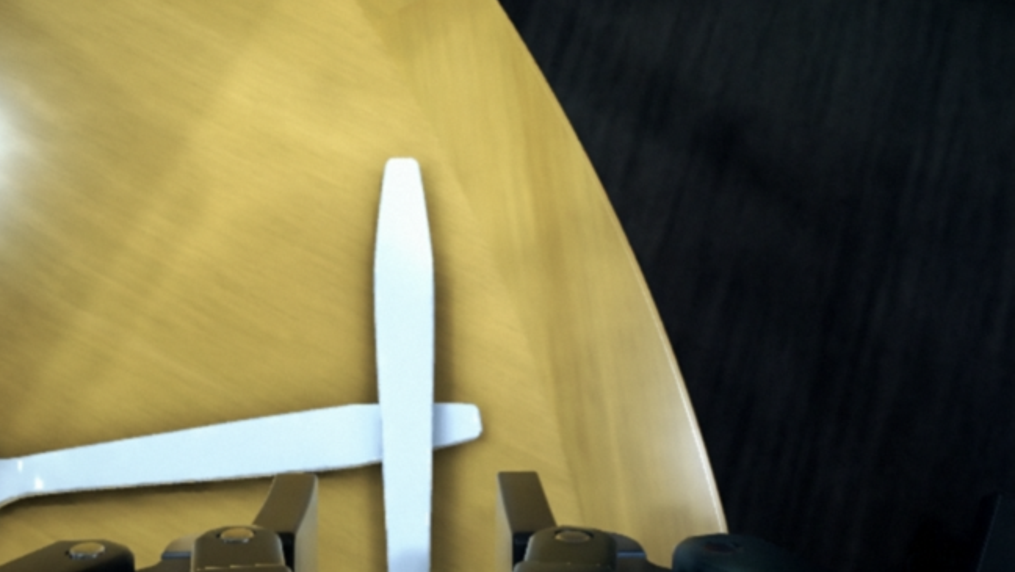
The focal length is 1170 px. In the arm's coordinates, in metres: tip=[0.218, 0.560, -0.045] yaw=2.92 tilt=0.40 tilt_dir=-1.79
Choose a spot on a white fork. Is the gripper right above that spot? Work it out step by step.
White fork: at (401, 458)
Where the gripper would land: (407, 551)
Gap right in the image ≈ -0.001 m
Gap up in the image ≈ 0.019 m
Image right, in the arm's axes = (cos(yaw), sin(yaw)) = (cos(2.92), sin(2.92)) = (-0.976, 0.220)
Image up, in the arm's axes = (-sin(yaw), cos(yaw)) = (-0.220, -0.976)
Move = gap right × image right + gap up × image up = -0.001 × (-0.976, 0.220) + 0.019 × (-0.220, -0.976) = (-0.003, -0.019) m
Goal = tip + move = (0.218, 0.560) + (-0.003, -0.019) = (0.215, 0.541) m
Length of the move = √((-0.003)² + (-0.019)²) = 0.019 m
Lined up (within 0.02 m)? 0.019 < 0.02, so yes
